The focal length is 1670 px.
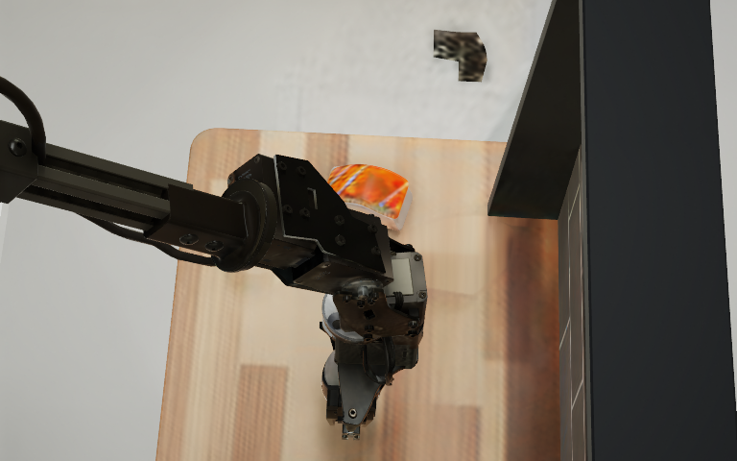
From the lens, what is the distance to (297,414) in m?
1.04

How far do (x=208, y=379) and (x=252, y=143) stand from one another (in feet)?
0.57

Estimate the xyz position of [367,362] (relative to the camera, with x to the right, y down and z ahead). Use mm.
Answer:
(-1, 72, 918)

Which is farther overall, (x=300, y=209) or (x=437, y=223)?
(x=437, y=223)

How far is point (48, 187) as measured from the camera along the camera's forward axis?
737 mm

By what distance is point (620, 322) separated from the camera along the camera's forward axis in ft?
2.24

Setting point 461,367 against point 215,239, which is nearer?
point 215,239

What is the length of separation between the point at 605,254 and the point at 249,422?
0.39 m

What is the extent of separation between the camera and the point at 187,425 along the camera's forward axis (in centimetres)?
103.1

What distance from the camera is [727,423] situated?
0.66 meters

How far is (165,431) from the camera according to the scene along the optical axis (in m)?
1.03

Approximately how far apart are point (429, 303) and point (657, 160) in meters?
0.38

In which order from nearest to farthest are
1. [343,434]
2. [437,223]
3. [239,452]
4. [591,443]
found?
[591,443] < [343,434] < [239,452] < [437,223]

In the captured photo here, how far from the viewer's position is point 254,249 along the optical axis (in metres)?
0.80

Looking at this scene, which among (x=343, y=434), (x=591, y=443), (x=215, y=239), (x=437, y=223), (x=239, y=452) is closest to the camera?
(x=591, y=443)

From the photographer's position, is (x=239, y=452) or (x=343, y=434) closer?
(x=343, y=434)

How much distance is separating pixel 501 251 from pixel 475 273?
0.079ft

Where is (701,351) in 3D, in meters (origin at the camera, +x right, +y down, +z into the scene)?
(0.135, 0.049, 0.678)

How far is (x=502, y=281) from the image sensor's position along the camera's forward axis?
1.08 metres

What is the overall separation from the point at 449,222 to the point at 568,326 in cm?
12.2

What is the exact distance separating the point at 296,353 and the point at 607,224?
390 mm

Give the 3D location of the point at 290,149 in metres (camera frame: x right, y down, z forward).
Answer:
(-0.053, -0.055, 1.126)

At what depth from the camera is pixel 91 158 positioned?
2.474 feet
